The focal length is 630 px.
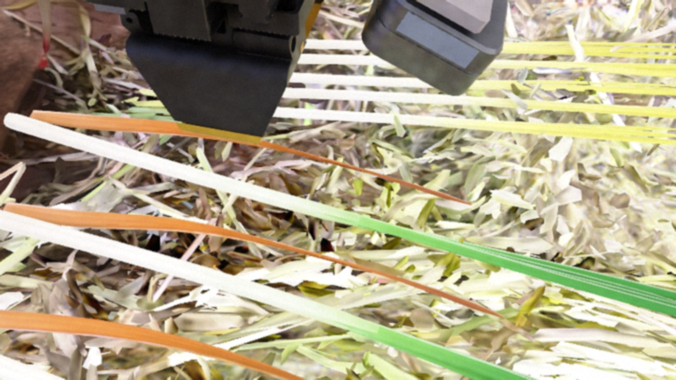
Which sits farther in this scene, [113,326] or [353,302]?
[353,302]

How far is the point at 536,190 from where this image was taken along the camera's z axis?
0.486 m

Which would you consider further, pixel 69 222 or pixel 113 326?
pixel 69 222

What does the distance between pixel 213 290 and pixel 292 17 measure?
0.618ft

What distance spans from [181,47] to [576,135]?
36.3 centimetres

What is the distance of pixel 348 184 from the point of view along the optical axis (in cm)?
56.2

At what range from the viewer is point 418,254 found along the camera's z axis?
0.389 m

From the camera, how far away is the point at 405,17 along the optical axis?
0.196 meters

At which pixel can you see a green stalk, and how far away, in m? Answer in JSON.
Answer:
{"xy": [620, 289], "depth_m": 0.333}

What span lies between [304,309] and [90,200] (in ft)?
0.552

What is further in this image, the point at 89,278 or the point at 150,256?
the point at 89,278

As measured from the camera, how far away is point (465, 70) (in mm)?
207

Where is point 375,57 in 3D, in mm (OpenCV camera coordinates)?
(33, -118, 565)

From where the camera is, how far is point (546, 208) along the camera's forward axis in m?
0.452

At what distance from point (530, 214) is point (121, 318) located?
327 millimetres

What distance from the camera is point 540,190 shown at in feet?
1.700

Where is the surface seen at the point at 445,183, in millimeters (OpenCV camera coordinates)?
(92, -6, 542)

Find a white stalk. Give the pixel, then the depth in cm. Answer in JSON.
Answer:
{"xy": [309, 93], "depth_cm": 53.9}

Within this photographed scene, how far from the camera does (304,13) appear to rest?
0.205 meters
